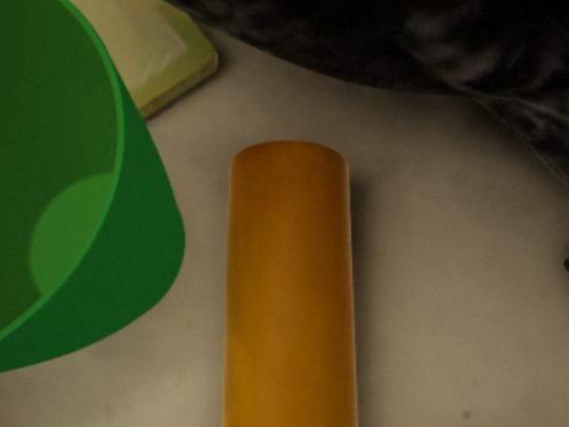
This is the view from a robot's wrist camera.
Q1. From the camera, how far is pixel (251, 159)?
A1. 12.5 cm

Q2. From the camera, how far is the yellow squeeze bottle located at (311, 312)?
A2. 11.1 cm

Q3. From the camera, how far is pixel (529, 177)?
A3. 15.0 cm

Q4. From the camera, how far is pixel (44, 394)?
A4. 14.5 cm

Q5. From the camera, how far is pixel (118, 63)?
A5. 16.6 cm

